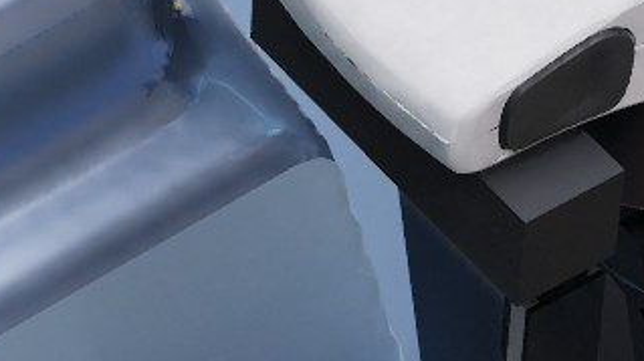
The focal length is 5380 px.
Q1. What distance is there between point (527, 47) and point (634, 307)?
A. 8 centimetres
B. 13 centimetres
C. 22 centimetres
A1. B. 13 centimetres

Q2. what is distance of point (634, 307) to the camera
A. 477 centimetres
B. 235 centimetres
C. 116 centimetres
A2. C. 116 centimetres

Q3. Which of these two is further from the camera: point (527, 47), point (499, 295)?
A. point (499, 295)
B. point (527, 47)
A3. A. point (499, 295)

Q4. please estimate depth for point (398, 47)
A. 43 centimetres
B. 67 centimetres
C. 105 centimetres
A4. C. 105 centimetres

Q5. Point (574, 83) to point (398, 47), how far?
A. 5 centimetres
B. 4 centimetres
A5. B. 4 centimetres

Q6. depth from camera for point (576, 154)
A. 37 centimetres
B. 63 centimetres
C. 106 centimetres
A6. C. 106 centimetres

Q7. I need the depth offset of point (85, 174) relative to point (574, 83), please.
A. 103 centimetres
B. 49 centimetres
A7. B. 49 centimetres

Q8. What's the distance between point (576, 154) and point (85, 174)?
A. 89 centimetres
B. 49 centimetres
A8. B. 49 centimetres

